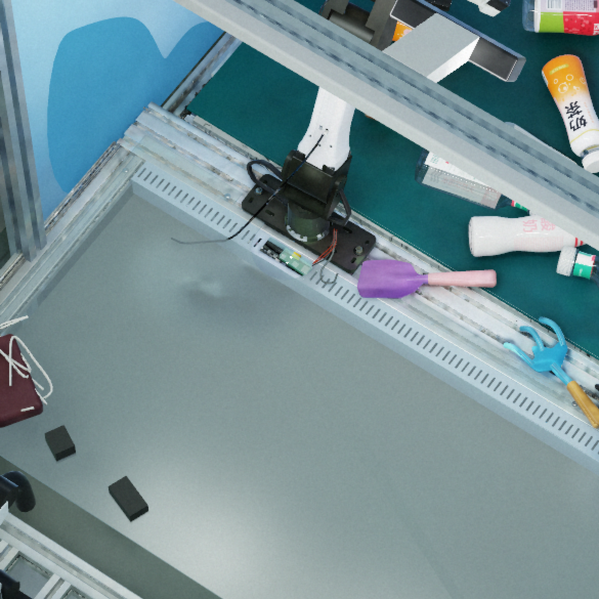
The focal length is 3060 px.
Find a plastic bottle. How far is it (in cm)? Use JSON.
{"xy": [581, 120], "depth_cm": 451.6}
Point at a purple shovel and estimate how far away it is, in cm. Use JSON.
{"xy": [387, 285], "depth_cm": 442.7}
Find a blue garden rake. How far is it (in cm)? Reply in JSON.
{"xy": [554, 358], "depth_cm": 437.1}
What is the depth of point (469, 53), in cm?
353.1
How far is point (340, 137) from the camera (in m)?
4.317
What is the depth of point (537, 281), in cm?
444.9
